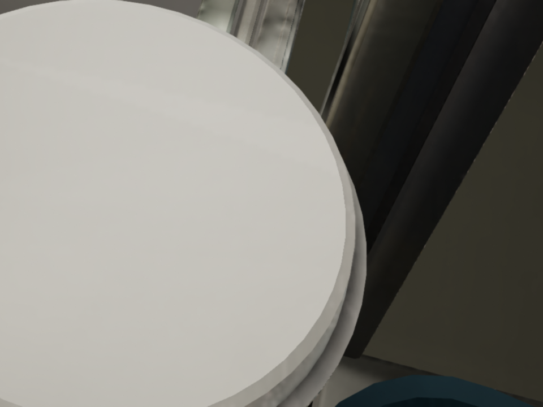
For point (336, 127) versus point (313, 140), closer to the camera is point (313, 140).
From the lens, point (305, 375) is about 10.7 inches away.
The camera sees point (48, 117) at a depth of 10.9 inches.
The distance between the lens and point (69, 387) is 9.8 inches.
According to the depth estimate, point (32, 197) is 10.5 inches from the camera.
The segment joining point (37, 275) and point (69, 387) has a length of 0.9 inches.
